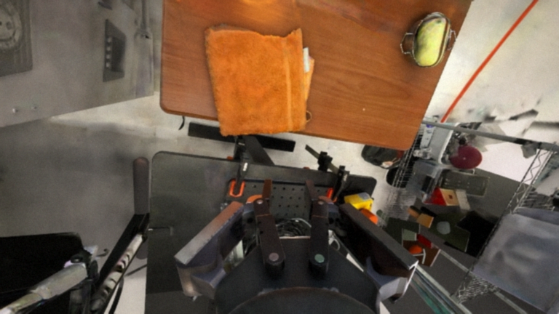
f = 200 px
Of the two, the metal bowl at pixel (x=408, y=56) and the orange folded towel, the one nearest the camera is the orange folded towel.
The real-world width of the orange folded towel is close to 7.4 inches.
